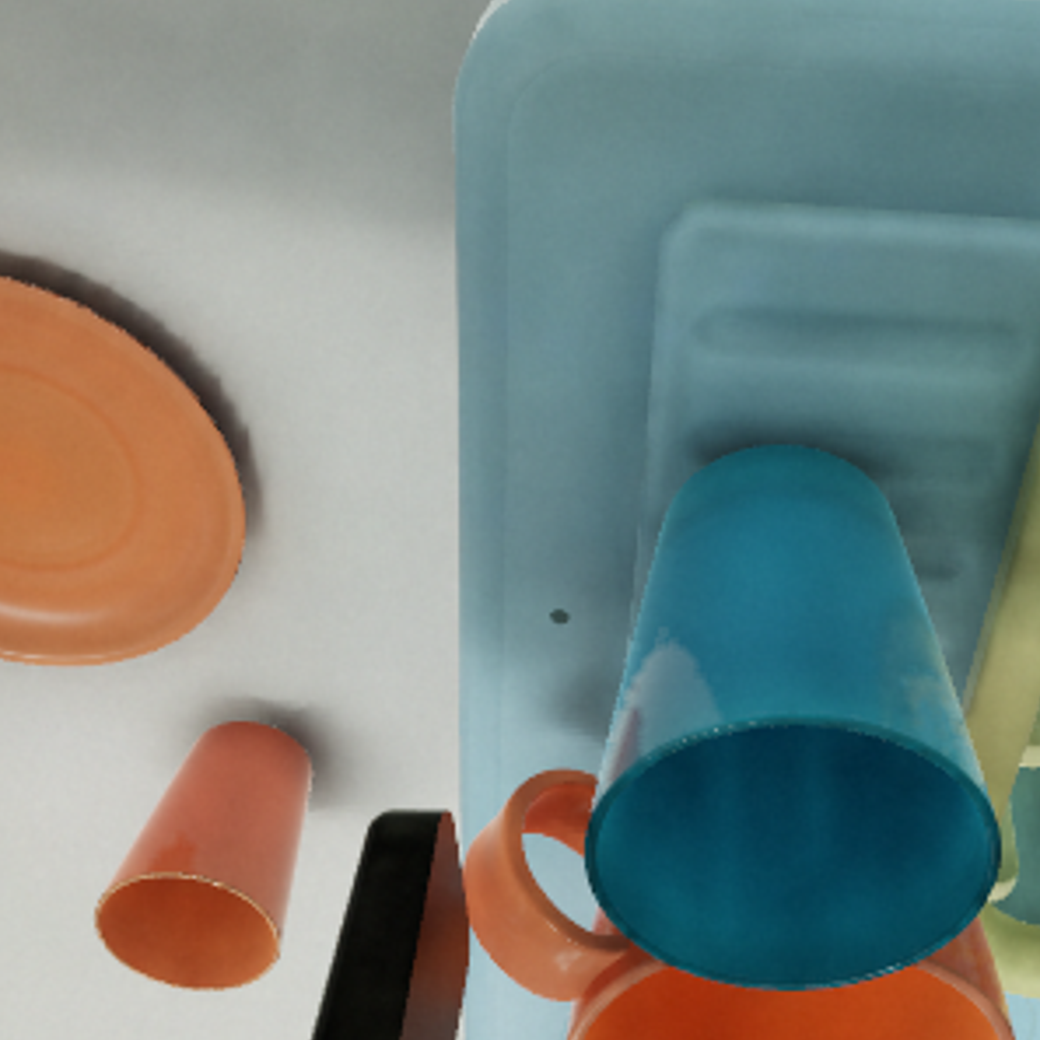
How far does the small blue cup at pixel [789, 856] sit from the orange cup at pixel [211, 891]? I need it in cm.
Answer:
22.7 centimeters
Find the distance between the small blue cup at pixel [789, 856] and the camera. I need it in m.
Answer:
Approximately 0.160 meters.
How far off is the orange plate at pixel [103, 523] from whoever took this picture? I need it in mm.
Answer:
Somewhere near 305 millimeters.
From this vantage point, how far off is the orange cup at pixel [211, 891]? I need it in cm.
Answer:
The camera is 34.0 centimeters from the orange cup at pixel [211, 891].
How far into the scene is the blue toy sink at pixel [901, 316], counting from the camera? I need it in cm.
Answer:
Close to 16.1 centimeters.
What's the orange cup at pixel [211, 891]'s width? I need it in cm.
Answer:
Around 3.7 centimeters, I'd say.
